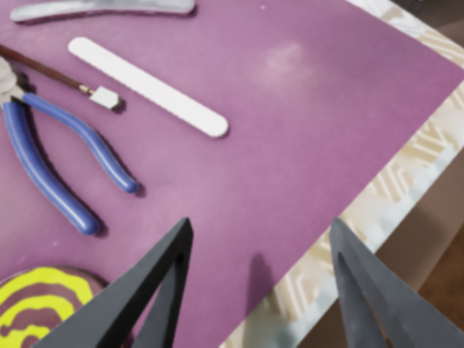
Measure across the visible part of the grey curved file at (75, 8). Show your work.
Actual size ≈ 18.3 cm
Endpoints: (10, 12), (195, 3)
Size in the image = √((195 − 10)² + (12 − 3)²) = 185 px
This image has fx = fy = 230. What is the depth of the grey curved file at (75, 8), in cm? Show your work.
Distance = focal length × actual size ÷ size in the image = 230 × 18.3 ÷ 185 = 22.8 cm
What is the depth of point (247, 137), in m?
0.20
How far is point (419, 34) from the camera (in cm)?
24.2
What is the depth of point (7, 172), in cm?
18.5
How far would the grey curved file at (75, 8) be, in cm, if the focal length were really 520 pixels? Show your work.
Distance = focal length × actual size ÷ size in the image = 520 × 18.3 ÷ 185 = 51.4 cm
